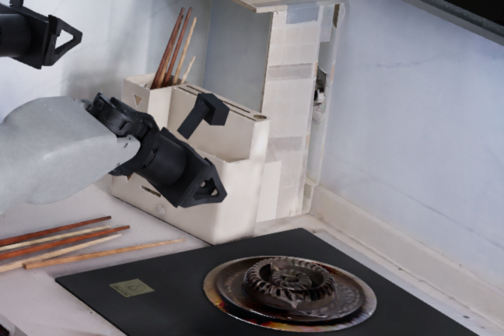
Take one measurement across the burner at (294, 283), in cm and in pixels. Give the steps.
Physical span ≈ 12.0 cm
Edges: (244, 278), (336, 288)
Span in the image = √((336 − 244)² + (288 − 278)²) = 93 px
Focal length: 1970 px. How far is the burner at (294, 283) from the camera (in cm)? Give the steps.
Distance = focal length × physical span / span in the image = 1970 × 12.0 / 93 = 254.2 cm
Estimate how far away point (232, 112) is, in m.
2.680
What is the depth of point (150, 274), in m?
2.557
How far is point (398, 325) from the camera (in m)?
2.495
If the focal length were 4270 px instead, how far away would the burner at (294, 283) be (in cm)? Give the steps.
Distance = focal length × physical span / span in the image = 4270 × 12.0 / 93 = 551.0 cm
